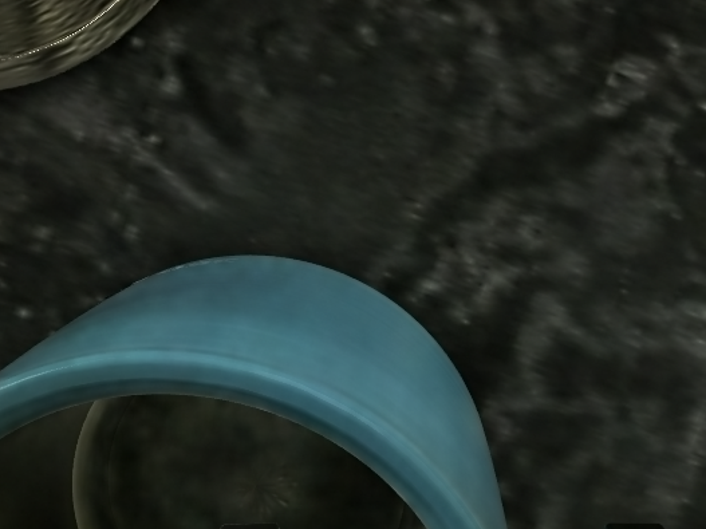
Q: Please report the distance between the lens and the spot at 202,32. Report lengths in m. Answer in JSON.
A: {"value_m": 0.187}
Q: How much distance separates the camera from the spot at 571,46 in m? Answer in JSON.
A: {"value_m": 0.184}
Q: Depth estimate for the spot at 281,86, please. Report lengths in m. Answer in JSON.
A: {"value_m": 0.187}
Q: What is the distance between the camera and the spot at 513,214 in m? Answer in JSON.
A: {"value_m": 0.188}
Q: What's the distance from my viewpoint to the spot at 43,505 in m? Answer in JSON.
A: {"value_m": 0.168}
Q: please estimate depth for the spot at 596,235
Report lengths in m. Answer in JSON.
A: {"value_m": 0.188}
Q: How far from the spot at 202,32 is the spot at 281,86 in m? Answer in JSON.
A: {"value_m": 0.017}
